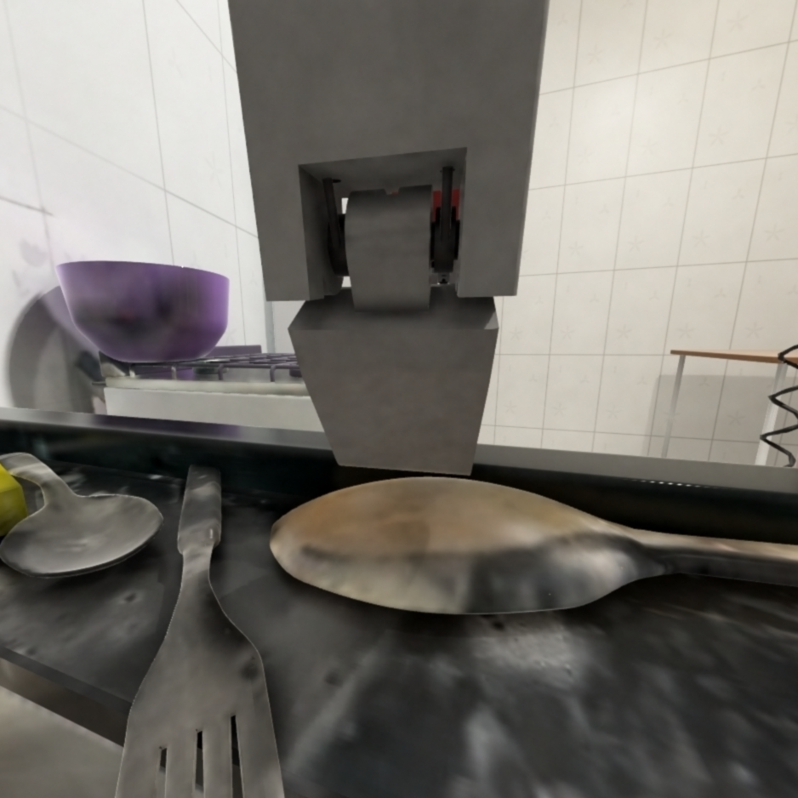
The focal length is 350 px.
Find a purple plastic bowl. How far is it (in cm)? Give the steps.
Location: (155, 312)
Edge pixels: (138, 362), (142, 262)
Apparent span = √((142 − 138)² + (362 − 262)²) = 100 px
True span ≈ 18.4 cm
Depth = focal length × true span ÷ apparent span = 350 × 18.4 ÷ 100 = 64.4 cm
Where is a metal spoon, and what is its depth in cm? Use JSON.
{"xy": [84, 546], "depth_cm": 11.6}
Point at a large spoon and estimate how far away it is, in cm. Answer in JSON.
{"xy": [445, 561], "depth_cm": 8.9}
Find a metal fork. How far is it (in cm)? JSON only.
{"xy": [216, 683], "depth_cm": 6.7}
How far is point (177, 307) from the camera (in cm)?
61.8
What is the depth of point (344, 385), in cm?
6.6
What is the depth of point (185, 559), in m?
0.094
